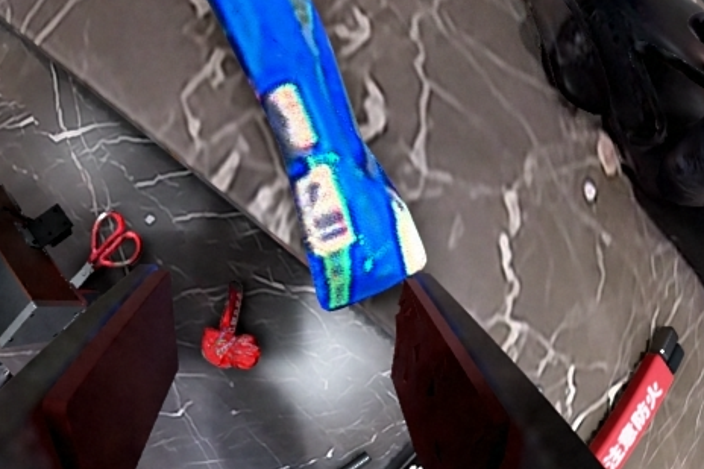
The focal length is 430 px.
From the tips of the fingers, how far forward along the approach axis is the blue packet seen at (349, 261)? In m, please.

0.065

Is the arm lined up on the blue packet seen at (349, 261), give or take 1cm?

no

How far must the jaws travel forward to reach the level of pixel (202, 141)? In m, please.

0.094

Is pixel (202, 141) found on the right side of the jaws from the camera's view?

no

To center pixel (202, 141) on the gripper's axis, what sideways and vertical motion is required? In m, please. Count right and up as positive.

-0.034, 0.032

